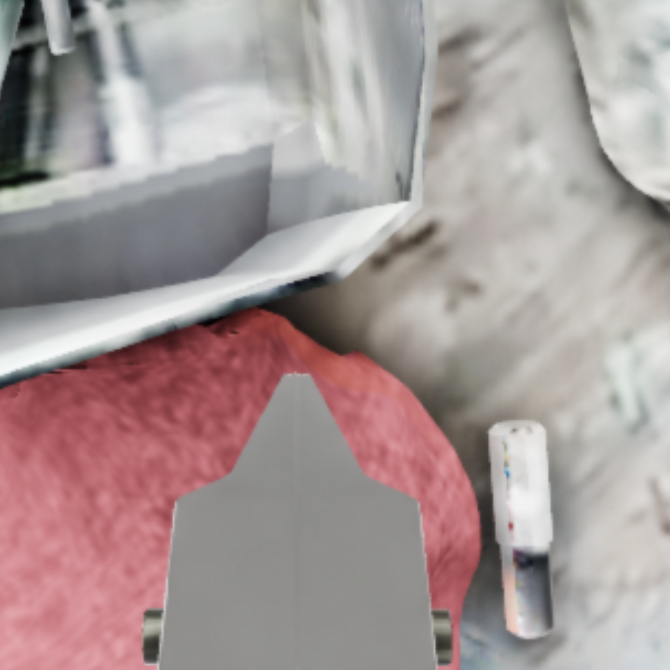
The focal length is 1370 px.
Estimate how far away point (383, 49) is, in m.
0.25
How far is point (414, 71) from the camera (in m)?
0.23
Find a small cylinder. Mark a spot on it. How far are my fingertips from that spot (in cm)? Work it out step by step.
Where the fingertips would meet: at (296, 375), depth: about 17.6 cm
Small cylinder: at (525, 514), depth: about 30.8 cm
Ahead = object depth - fingertip depth = 30.8 - 17.6 = 13.2 cm
Right of the fingertips: about 5.1 cm
Down from the fingertips: about 3.8 cm
Total distance = sqrt(ahead^2 + right^2 + down^2) = sqrt(13.2^2 + 5.1^2 + 3.8^2) = 14.7 cm
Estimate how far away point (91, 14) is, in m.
0.29
